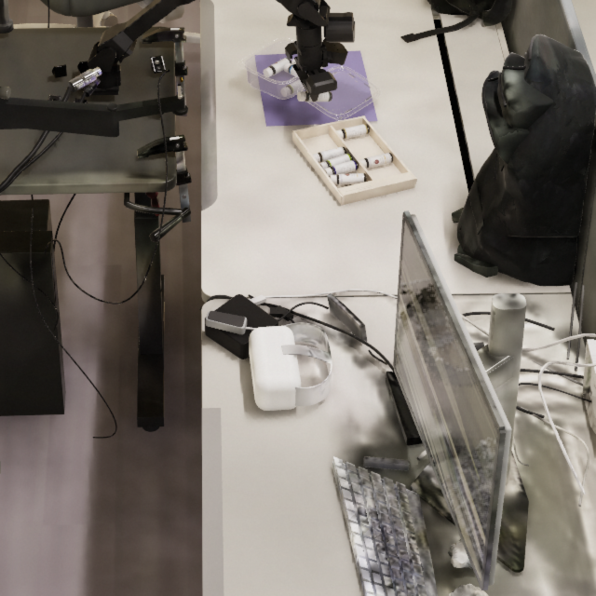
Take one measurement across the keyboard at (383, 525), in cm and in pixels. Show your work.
Physical size ≈ 14.0 cm
Edges: (349, 534), (423, 516)
Size in pixels = √((423 - 349)² + (534 - 516)²) = 76 px
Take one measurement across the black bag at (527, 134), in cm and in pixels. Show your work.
Physical size ≈ 49.9 cm
Edges: (508, 275), (542, 34)
Size in pixels = √((542 - 508)² + (275 - 34)²) = 243 px
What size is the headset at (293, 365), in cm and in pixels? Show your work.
Physical size ≈ 15.9 cm
Edges: (251, 370), (332, 361)
Size in pixels = √((332 - 251)² + (370 - 361)²) = 81 px
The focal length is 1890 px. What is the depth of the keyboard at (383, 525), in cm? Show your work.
Depth = focal length · physical size / size in pixels = 1890 · 14.0 / 76 = 348.2 cm
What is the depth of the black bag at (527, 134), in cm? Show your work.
Depth = focal length · physical size / size in pixels = 1890 · 49.9 / 243 = 388.1 cm
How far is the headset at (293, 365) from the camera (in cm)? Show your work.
Depth = focal length · physical size / size in pixels = 1890 · 15.9 / 81 = 371.0 cm
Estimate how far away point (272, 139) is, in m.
4.335
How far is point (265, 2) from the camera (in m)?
4.846
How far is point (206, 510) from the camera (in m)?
3.367
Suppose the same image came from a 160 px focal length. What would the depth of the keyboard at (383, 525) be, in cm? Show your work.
Depth = focal length · physical size / size in pixels = 160 · 14.0 / 76 = 29.5 cm
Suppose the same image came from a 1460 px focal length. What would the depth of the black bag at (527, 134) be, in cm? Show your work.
Depth = focal length · physical size / size in pixels = 1460 · 49.9 / 243 = 299.8 cm
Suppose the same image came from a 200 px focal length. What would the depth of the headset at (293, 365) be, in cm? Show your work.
Depth = focal length · physical size / size in pixels = 200 · 15.9 / 81 = 39.3 cm
